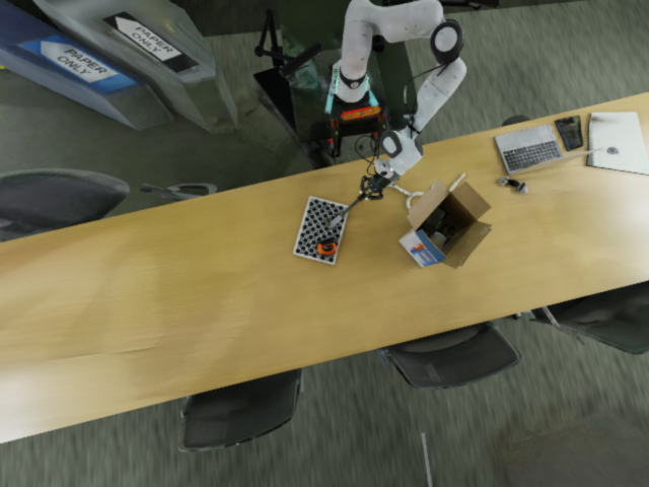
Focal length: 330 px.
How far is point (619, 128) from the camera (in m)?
1.692
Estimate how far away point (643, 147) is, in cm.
167.4
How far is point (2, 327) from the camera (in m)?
1.463
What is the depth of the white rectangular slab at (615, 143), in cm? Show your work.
True size ≈ 29.5 cm
Edge pixels: (587, 143), (643, 143)
Size in the image = 643 - 587 = 56 px
Distance = focal length × true size / size in the image = 330 × 29.5 / 56 = 173.8 cm
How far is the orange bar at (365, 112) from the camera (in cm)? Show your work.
True size ≈ 22.3 cm
Edge pixels: (337, 118), (383, 109)
Size in the image = √((383 - 337)² + (118 - 109)²) = 47 px
Distance = focal length × true size / size in the image = 330 × 22.3 / 47 = 156.6 cm
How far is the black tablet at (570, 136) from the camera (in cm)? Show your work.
True size ≈ 18.0 cm
Edge pixels: (566, 117), (573, 150)
Size in the image = √((573 - 566)² + (150 - 117)²) = 34 px
Distance = focal length × true size / size in the image = 330 × 18.0 / 34 = 174.7 cm
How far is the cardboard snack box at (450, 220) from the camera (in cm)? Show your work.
True size ≈ 39.5 cm
Edge pixels: (415, 260), (476, 191)
Size in the image = √((476 - 415)² + (260 - 191)²) = 92 px
Distance = focal length × true size / size in the image = 330 × 39.5 / 92 = 141.7 cm
